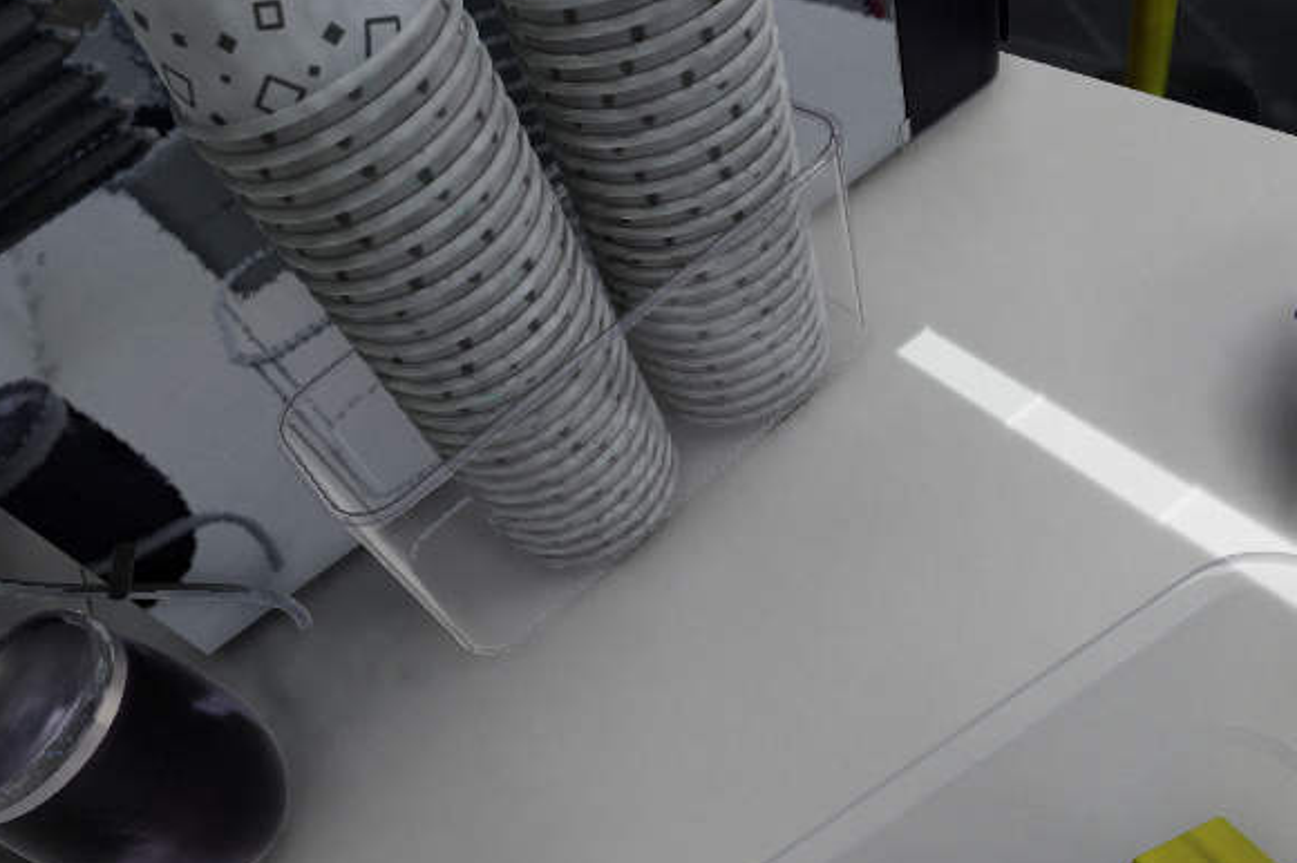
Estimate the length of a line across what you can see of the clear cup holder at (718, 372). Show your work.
Actual size ≈ 23.1 cm
Opposite edges: (370, 549), (845, 138)
Size in the image = sqrt((845 - 370)^2 + (549 - 138)^2) = 628 px
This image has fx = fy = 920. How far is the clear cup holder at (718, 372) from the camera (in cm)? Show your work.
Distance = focal length * actual size / size in the image = 920 * 23.1 / 628 = 33.8 cm
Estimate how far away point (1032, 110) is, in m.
0.479
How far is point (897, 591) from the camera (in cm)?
34.7
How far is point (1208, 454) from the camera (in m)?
0.336
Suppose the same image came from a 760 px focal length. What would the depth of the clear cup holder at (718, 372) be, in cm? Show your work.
Distance = focal length * actual size / size in the image = 760 * 23.1 / 628 = 28.0 cm
